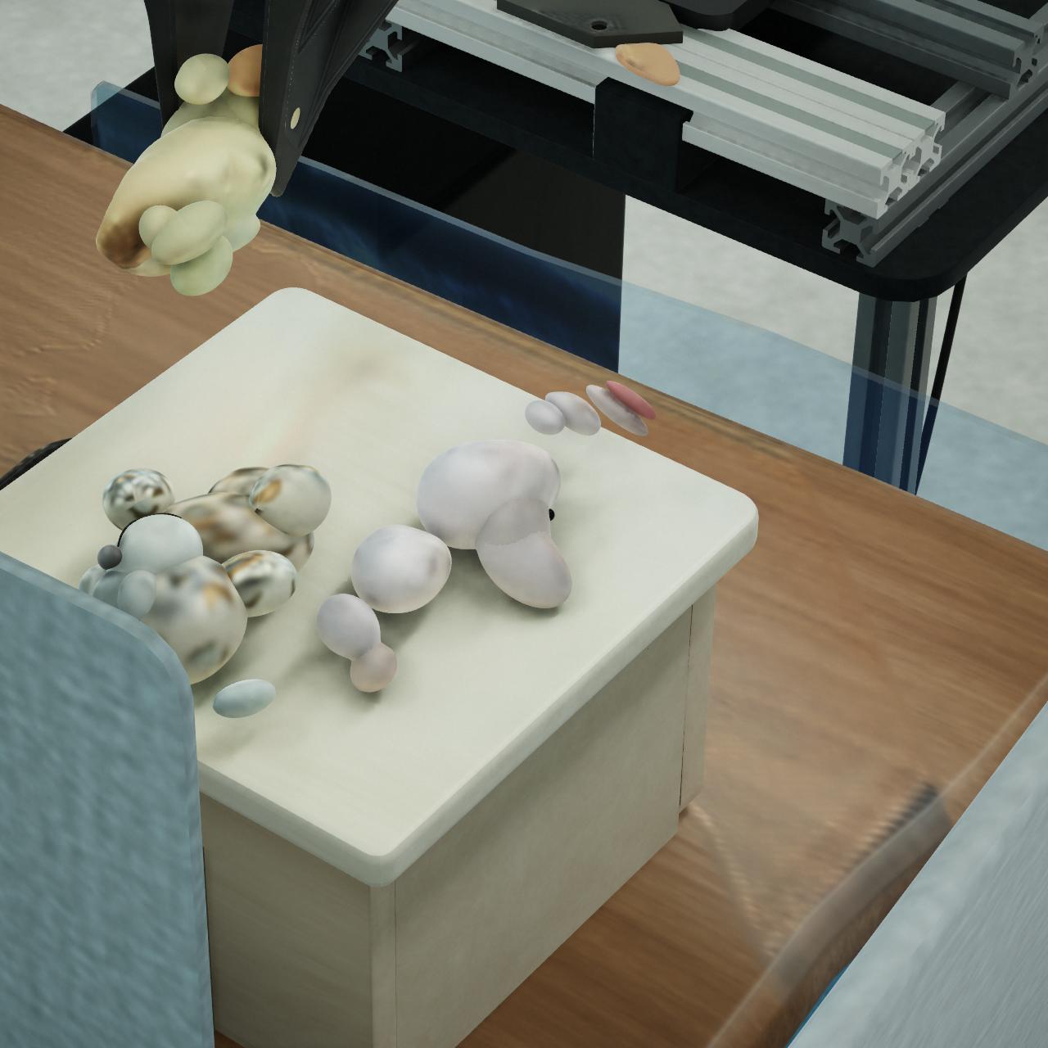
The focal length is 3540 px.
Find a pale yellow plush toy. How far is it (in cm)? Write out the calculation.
Pixel: (210, 143)
Opposite edges: (158, 139), (267, 196)
Size in the image = sqrt((267 - 158)^2 + (196 - 139)^2) = 123 px
True size: about 2.9 cm
Depth = focal length * true size / size in the image = 3540 * 2.9 / 123 = 83.5 cm
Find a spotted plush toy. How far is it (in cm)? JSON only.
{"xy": [213, 584], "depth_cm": 76.9}
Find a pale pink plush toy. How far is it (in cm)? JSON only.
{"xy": [472, 492], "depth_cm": 79.7}
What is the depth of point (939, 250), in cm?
109.9
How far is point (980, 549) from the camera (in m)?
0.982
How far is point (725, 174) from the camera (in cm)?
112.8
